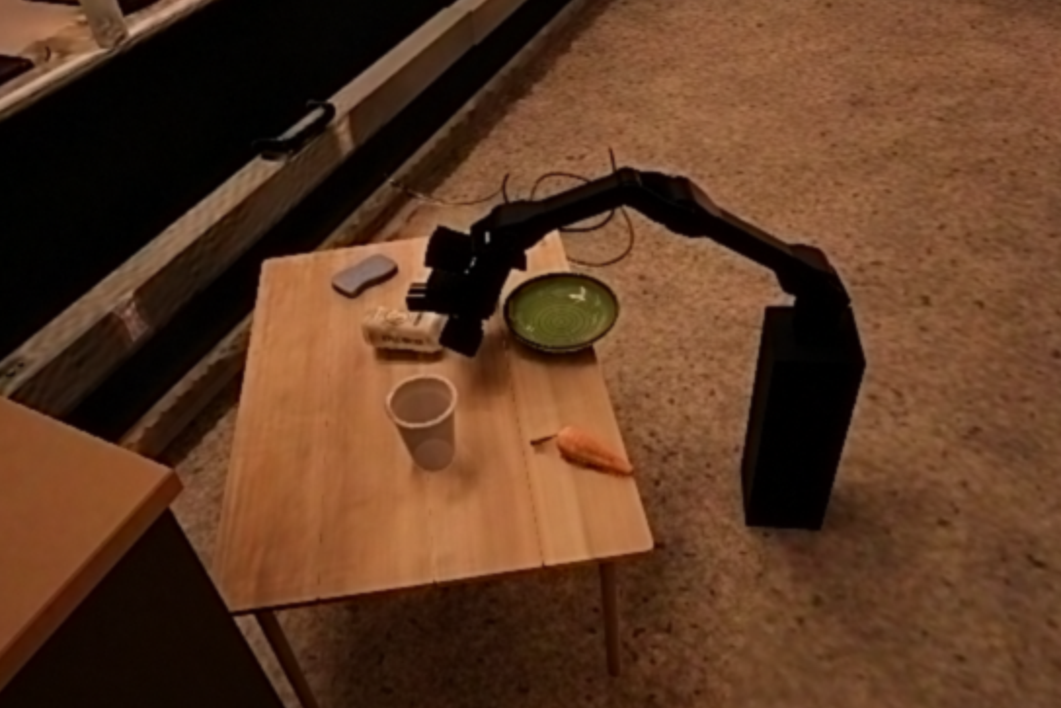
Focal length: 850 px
> Give the 3D distance separating the white plastic bottle at pixel (389, 334) and the blue sponge at pixel (371, 272). In meters, please. Format: JSON
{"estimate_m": 0.24}
> Which of these two is further from the camera: the white translucent plastic cup at pixel (420, 396), the green round dish at pixel (586, 299)? Format: JSON
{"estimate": "green round dish"}
> What does the white translucent plastic cup at pixel (420, 396) measure lengthwise in meters? Format: JSON
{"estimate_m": 0.14}
> What is the true 3D distance from the white translucent plastic cup at pixel (420, 396) to the orange toy carrot at pixel (570, 443) in meters? Format: JSON
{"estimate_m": 0.23}
